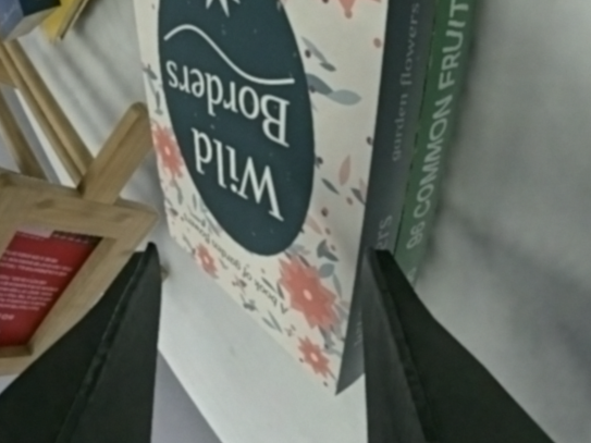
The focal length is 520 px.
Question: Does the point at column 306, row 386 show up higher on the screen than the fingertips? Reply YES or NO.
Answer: NO

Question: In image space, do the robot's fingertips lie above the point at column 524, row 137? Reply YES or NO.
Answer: NO

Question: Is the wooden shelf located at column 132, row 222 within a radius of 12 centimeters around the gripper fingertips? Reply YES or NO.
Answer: NO

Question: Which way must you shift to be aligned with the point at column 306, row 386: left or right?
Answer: right

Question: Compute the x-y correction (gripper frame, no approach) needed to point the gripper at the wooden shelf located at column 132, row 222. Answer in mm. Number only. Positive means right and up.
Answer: [-100, -88]

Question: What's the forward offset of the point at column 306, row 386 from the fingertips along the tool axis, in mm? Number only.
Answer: 122

